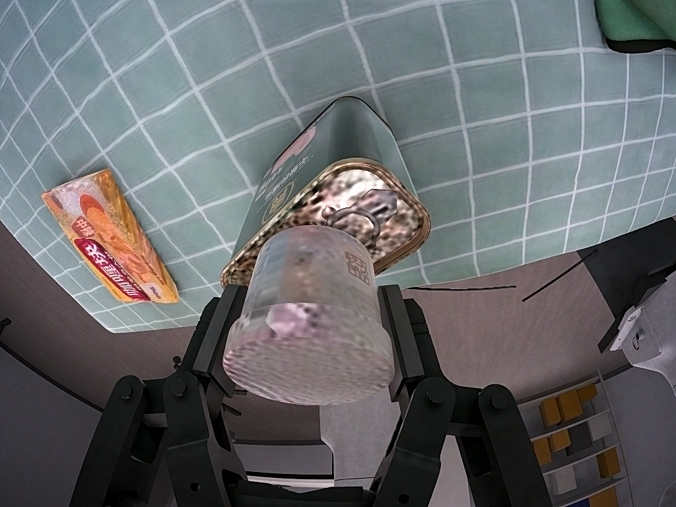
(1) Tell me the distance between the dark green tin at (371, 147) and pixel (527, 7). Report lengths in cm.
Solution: Somewhere around 13.8 centimeters.
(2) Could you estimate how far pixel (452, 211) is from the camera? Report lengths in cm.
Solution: 21.7 centimeters from the camera.
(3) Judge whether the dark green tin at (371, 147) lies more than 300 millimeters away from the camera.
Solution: No.
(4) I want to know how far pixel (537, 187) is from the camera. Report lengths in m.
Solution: Roughly 0.199 meters.
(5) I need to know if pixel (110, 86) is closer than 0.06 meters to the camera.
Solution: No.
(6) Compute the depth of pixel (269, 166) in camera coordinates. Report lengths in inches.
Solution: It's 7.5 inches away.
